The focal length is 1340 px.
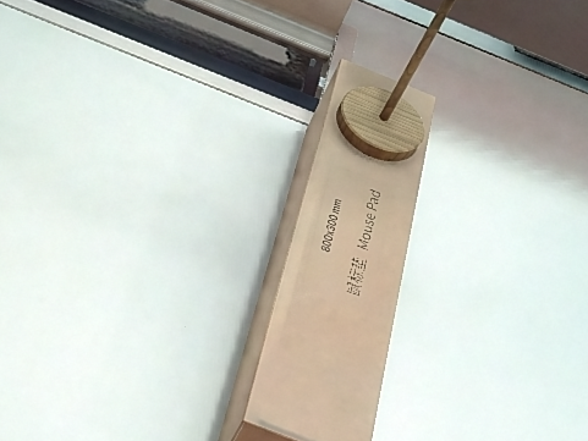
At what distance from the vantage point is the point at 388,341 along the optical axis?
70.8 centimetres

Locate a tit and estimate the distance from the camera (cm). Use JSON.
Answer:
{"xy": [364, 114], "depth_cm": 80.7}

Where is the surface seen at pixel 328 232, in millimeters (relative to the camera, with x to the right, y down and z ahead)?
(19, 7, 746)

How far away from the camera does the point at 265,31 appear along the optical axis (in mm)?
957

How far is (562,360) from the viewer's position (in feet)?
2.755

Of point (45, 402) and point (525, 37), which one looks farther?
point (525, 37)

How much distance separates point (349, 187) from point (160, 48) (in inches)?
7.87

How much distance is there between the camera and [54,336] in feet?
2.351

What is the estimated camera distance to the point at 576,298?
2.892 feet

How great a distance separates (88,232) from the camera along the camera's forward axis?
77.3 cm

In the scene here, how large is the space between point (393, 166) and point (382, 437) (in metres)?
0.162

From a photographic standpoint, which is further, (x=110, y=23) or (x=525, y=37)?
(x=525, y=37)

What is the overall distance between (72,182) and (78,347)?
0.120 metres

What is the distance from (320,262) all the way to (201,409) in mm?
103

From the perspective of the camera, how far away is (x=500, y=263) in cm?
87.8

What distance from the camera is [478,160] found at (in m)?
0.939

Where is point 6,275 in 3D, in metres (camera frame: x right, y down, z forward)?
(-0.158, 0.030, 0.732)

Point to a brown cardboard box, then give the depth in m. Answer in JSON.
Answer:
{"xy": [294, 356], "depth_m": 0.679}
